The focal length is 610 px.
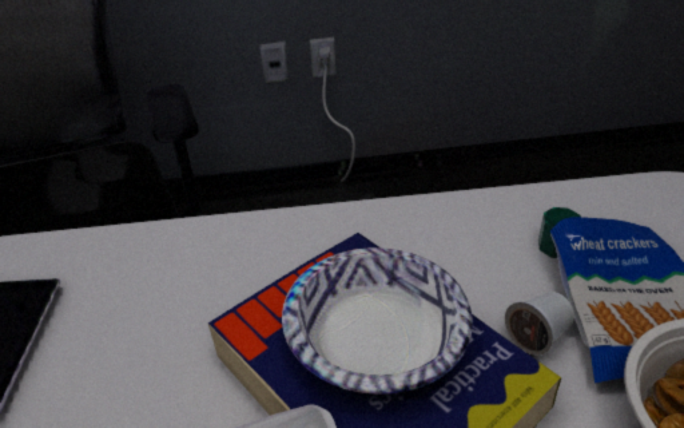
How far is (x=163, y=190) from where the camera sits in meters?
1.28

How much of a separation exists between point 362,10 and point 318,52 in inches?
6.71

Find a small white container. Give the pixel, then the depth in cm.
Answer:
(553, 320), 53.0 cm

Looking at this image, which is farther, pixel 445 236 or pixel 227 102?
pixel 227 102

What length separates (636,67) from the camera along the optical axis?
191.8 centimetres

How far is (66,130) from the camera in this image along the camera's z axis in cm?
141.3

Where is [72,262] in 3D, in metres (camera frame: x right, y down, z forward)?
(-0.296, 0.054, 0.669)

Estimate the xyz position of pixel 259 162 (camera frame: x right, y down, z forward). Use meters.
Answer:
(-0.262, -0.164, 1.943)

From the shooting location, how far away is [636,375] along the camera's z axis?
18.19 inches

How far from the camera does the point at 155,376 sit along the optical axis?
1.803ft

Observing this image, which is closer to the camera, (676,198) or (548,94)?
(676,198)

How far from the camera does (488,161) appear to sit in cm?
204.6

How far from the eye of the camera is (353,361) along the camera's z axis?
494 mm

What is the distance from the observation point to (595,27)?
5.937 feet

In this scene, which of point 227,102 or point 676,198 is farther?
point 227,102

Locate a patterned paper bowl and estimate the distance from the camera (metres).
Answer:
(384, 347), 0.504 metres

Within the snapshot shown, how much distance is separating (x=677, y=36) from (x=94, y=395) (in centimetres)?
195.7

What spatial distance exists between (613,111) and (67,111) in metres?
1.65

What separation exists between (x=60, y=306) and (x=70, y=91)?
86.7 cm
